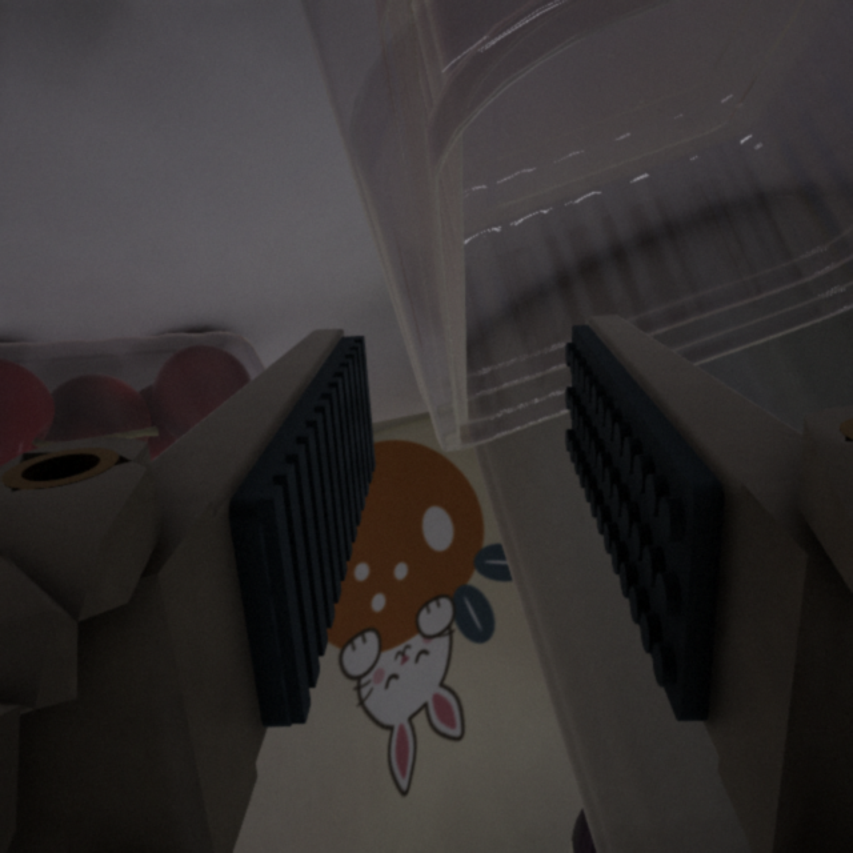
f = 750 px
[INFO] the spot at pixel <671, 804> forward offset from fingertips along the gripper's axis: 120mm.
[INFO] fingertip approach offset of the spot at pixel <199, 3>: 28mm.
[INFO] end effector to the spot at pixel <53, 176> axial: 45mm.
[INFO] left/right shift for the spot at pixel <671, 804>: 80mm to the right.
